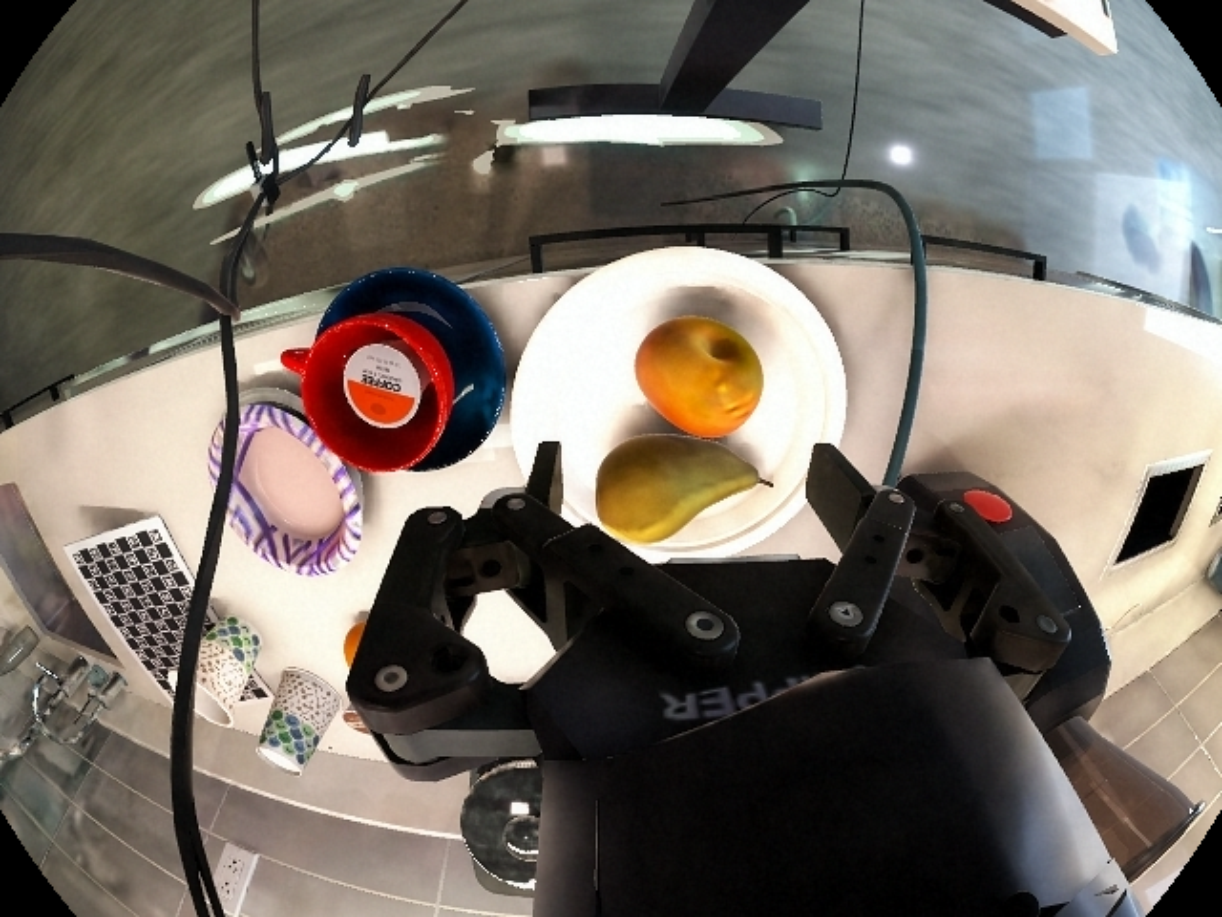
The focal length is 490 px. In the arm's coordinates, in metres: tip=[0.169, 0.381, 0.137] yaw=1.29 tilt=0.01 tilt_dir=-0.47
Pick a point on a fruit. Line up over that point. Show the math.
Fruit: at (718, 388)
Where the gripper would land: (658, 376)
Error right in the image ≈ 0.030 m
Error up in the image ≈ -0.002 m
Image right, in the arm's axes = (cos(yaw), sin(yaw)) = (cos(1.29), sin(1.29)) = (0.277, 0.961)
Image up, in the arm's axes = (-sin(yaw), cos(yaw)) = (-0.961, 0.277)
Move = error right × image right + error up × image up = 0.030 × (0.277, 0.961) + (-0.002) × (-0.961, 0.277) = (0.010, 0.028) m
New position = tip + move = (0.169, 0.381) + (0.010, 0.028) = (0.179, 0.409) m
Distance to move = √(0.010² + 0.028²) = 0.030 m
Lined up before the move (within 0.02 m)? 0.030 ≥ 0.02, so no
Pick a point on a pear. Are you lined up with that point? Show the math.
Pear: at (673, 474)
Where the gripper would land: (658, 376)
Error right in the image ≈ 0.012 m
Error up in the image ≈ -0.060 m
Image right, in the arm's axes = (cos(yaw), sin(yaw)) = (cos(1.29), sin(1.29)) = (0.277, 0.961)
Image up, in the arm's axes = (-sin(yaw), cos(yaw)) = (-0.961, 0.277)
Move = error right × image right + error up × image up = 0.012 × (0.277, 0.961) + (-0.060) × (-0.961, 0.277) = (0.061, -0.005) m
New position = tip + move = (0.169, 0.381) + (0.061, -0.005) = (0.230, 0.376) m
Distance to move = √(0.061² + (-0.005)²) = 0.061 m
Lined up (within 0.02 m)? 0.061 ≥ 0.02, so no
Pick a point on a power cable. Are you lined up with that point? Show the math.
Power cable: at (890, 474)
Where the gripper would land: (658, 376)
Error right in the image ≈ 0.141 m
Error up in the image ≈ -0.048 m
Image right, in the arm's axes = (cos(yaw), sin(yaw)) = (cos(1.29), sin(1.29)) = (0.277, 0.961)
Image up, in the arm's axes = (-sin(yaw), cos(yaw)) = (-0.961, 0.277)
Move = error right × image right + error up × image up = 0.141 × (0.277, 0.961) + (-0.048) × (-0.961, 0.277) = (0.085, 0.122) m
New position = tip + move = (0.169, 0.381) + (0.085, 0.122) = (0.254, 0.503) m
Distance to move = √(0.085² + 0.122²) = 0.149 m
Lined up (within 0.02 m)? 0.149 ≥ 0.02, so no
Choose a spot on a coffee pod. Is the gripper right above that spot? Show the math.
Coffee pod: at (367, 377)
Where the gripper would land: (658, 376)
Error right in the image ≈ -0.162 m
Error up in the image ≈ 0.003 m
Image right, in the arm's axes = (cos(yaw), sin(yaw)) = (cos(1.29), sin(1.29)) = (0.277, 0.961)
Image up, in the arm's axes = (-sin(yaw), cos(yaw)) = (-0.961, 0.277)
Move = error right × image right + error up × image up = -0.162 × (0.277, 0.961) + 0.003 × (-0.961, 0.277) = (-0.048, -0.155) m
New position = tip + move = (0.169, 0.381) + (-0.048, -0.155) = (0.121, 0.226) m
Distance to move = √((-0.048)² + (-0.155)²) = 0.162 m
Lined up (within 0.02 m)? 0.162 ≥ 0.02, so no
